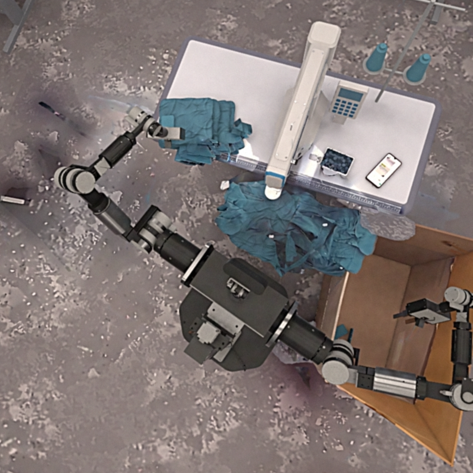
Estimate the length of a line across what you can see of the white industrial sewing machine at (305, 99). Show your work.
Real span ~ 69.5 cm
Edges: (269, 198), (334, 24)
Apparent span = sqrt((334 - 269)**2 + (198 - 24)**2) = 186 px
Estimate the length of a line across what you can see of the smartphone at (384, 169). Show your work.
Real span ~ 16.4 cm
Edges: (371, 184), (396, 157)
Apparent span = sqrt((396 - 371)**2 + (184 - 157)**2) = 37 px
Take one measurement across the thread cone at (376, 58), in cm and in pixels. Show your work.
Real span ~ 12.1 cm
Edges: (369, 70), (386, 45)
Apparent span = sqrt((386 - 369)**2 + (70 - 45)**2) = 30 px
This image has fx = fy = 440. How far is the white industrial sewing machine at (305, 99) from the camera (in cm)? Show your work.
Distance = focal length * real span / apparent span = 440 * 69.5 / 186 = 164.4 cm
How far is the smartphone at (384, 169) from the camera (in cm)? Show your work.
Distance = focal length * real span / apparent span = 440 * 16.4 / 37 = 195.0 cm
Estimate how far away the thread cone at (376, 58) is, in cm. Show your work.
Distance = focal length * real span / apparent span = 440 * 12.1 / 30 = 177.5 cm
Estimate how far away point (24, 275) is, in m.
2.784
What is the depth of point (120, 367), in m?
2.614
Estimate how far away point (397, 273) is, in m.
2.545
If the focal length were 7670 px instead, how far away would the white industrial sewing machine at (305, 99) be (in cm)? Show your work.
Distance = focal length * real span / apparent span = 7670 * 69.5 / 186 = 2865.9 cm
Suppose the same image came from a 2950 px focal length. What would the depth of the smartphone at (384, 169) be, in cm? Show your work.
Distance = focal length * real span / apparent span = 2950 * 16.4 / 37 = 1307.6 cm
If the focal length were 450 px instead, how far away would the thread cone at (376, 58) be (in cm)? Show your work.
Distance = focal length * real span / apparent span = 450 * 12.1 / 30 = 181.5 cm
